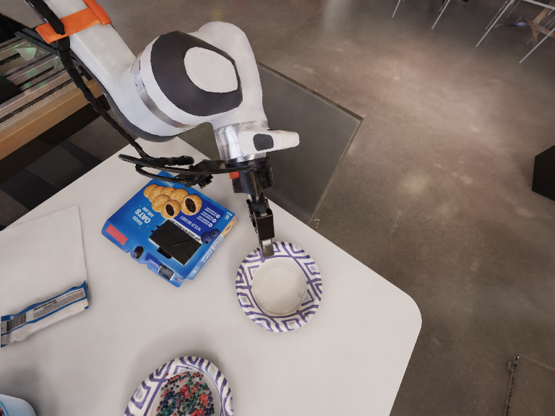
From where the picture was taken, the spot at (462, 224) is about 135.2 centimetres away.
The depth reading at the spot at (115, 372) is 33.3 centimetres.
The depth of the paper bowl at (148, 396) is 30.8 centimetres.
